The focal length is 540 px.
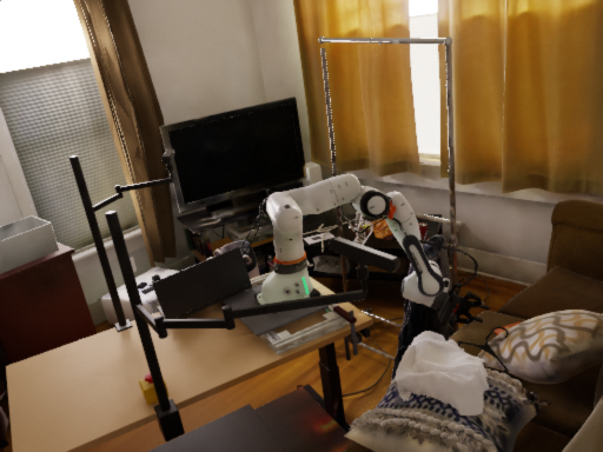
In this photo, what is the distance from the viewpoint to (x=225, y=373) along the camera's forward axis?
177.9 centimetres

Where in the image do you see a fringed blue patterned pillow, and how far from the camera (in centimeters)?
(499, 432), 158.7 centimeters

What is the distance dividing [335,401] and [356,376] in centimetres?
52.2

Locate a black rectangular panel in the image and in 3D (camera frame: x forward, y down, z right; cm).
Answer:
[193, 280], at (208.5, 21.0, -41.2)

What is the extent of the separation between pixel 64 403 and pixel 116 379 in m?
0.169

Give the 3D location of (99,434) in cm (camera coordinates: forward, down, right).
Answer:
(158.2, 60.7, -58.7)

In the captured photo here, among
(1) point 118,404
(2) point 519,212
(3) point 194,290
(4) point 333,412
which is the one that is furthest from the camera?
(2) point 519,212

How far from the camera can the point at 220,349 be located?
75.50 inches

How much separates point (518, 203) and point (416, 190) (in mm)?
720

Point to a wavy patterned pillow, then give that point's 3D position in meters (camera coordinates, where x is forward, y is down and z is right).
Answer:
(545, 356), at (1.665, 0.398, 0.747)

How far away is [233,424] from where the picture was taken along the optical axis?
2.288 metres

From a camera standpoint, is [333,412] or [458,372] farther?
[333,412]

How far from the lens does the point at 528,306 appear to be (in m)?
2.391

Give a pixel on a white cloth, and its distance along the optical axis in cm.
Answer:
(454, 374), 169.2 cm

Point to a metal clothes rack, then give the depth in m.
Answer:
(450, 123), 2.187 m

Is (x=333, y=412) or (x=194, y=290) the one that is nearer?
(x=194, y=290)

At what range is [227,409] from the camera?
107.21 inches

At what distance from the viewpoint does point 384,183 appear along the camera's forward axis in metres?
3.943

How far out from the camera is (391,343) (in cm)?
305.6

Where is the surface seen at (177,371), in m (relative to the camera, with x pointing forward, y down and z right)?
(1.826, 0.488, -0.417)

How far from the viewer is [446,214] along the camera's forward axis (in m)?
3.664

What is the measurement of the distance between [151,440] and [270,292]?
112.0 cm
